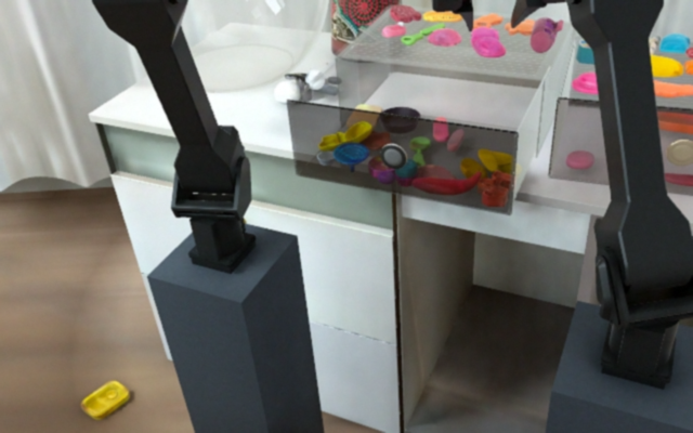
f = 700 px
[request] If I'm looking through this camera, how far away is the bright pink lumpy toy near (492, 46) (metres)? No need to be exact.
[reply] ~1.0 m
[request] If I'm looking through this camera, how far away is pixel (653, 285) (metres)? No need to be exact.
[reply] ~0.6 m
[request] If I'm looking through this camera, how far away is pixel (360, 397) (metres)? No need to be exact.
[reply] ~1.4 m
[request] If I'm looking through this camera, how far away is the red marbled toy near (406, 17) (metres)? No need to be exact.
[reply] ~1.2 m
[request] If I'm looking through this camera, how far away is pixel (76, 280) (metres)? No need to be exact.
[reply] ~1.9 m
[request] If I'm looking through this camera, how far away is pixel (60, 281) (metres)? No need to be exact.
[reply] ~1.9 m
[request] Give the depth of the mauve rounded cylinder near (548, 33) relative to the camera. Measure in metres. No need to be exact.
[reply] ~1.0 m
